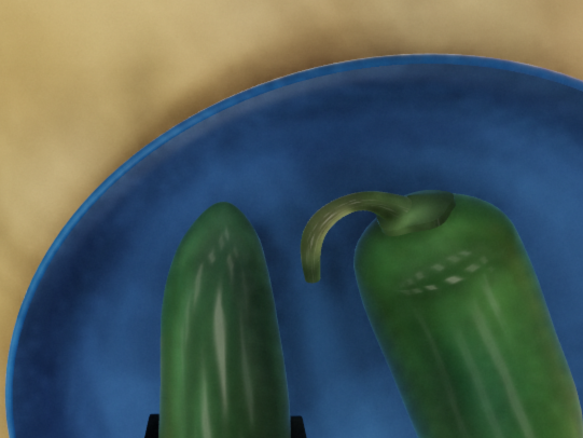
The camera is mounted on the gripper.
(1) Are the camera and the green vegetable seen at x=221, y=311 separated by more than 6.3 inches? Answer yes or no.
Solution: No.
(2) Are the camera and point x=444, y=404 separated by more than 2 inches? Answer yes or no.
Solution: Yes.
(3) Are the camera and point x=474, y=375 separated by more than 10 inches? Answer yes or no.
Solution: No.
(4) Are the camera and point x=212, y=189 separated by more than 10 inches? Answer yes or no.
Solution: No.
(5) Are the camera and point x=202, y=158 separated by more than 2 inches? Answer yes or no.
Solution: Yes.
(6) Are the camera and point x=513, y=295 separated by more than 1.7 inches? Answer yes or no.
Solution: Yes.
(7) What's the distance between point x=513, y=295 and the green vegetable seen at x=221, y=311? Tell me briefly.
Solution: Estimated: 2.2 inches.
